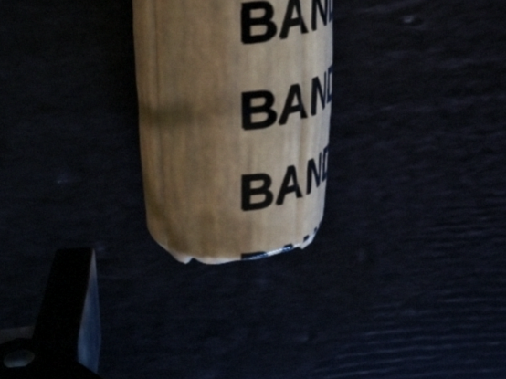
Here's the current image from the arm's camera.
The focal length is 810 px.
(1) Vertically, in the gripper's view, how far is the surface at (220, 74) from the jaws' center line? A rough figure will do.
Solution: up by 3cm
(2) How far must I push the gripper forward so the fingertips line up with the tan patterned cylinder at pixel (253, 137)? A rough figure will do.
Solution: roughly 3cm
(3) Relative to my gripper, is the surface at (220, 74) on the left or the right?
Solution: left
(4) Relative to my fingertips, how far to the side is the tan patterned cylinder at pixel (253, 137)? A rough figure will do.
Solution: left by 1cm
